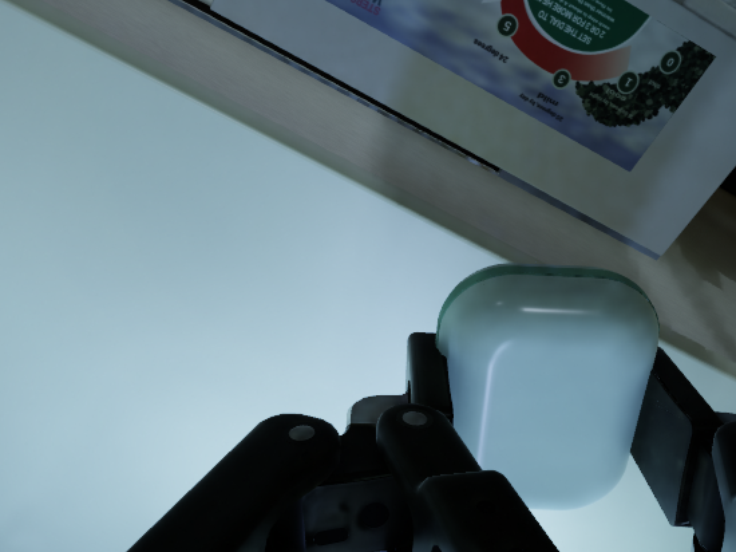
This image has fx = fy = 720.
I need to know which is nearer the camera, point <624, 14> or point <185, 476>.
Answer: Point <185, 476>
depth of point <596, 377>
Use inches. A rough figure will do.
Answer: 6 in
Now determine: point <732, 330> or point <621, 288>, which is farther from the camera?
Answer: Point <732, 330>
